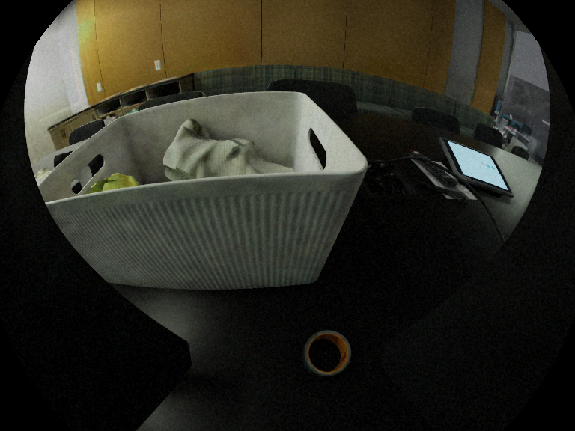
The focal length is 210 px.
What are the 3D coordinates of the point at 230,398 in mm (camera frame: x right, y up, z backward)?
(-55, -177, -143)

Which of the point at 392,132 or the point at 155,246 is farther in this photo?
the point at 392,132

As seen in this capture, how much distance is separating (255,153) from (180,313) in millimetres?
275

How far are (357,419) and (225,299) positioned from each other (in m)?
0.199

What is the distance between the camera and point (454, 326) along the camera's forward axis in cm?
3.2

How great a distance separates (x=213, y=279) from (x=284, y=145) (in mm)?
289

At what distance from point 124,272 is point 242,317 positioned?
0.153m

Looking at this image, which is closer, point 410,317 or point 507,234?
point 410,317

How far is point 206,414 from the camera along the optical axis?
4.98 inches

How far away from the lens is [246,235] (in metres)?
0.160

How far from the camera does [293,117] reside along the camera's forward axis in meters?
0.362

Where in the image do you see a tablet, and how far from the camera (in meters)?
[492,183], 0.395 meters

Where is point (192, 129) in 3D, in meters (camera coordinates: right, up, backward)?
(-0.163, 0.147, -0.312)

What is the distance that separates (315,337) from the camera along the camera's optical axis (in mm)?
174

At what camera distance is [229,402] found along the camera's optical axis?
0.459 feet

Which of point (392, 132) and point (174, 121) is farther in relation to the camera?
point (392, 132)

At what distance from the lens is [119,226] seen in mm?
135

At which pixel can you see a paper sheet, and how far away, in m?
(462, 188), 0.432 m

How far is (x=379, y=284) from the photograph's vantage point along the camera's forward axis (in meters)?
0.244
